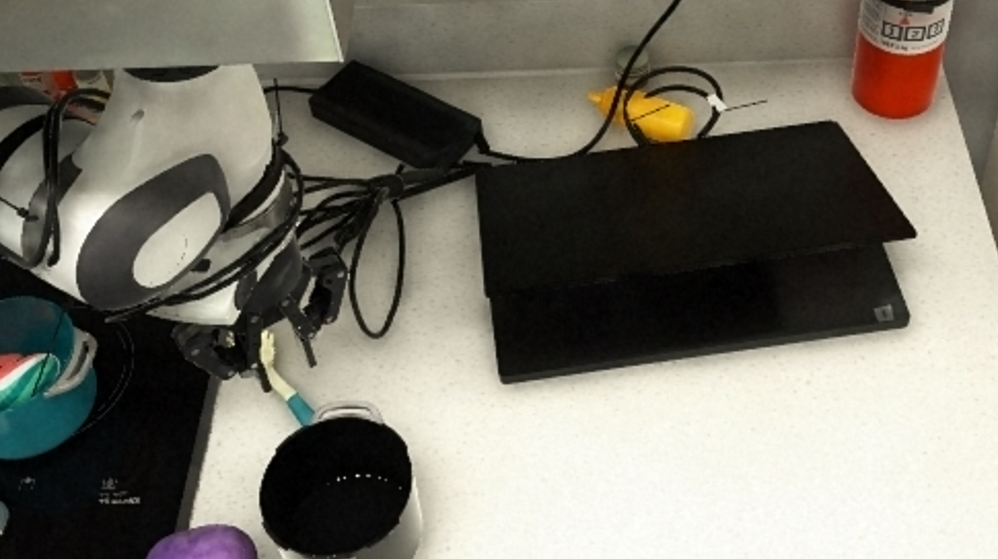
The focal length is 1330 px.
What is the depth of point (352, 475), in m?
1.075
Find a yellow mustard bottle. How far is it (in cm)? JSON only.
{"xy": [682, 120], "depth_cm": 128.9}
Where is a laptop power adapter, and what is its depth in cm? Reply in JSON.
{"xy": [387, 101], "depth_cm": 134.3}
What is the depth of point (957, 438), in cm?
107.6
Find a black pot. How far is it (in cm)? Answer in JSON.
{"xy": [373, 533], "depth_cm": 104.0}
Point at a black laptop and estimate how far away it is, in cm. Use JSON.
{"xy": [789, 253], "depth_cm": 108.3}
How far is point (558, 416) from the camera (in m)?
1.108
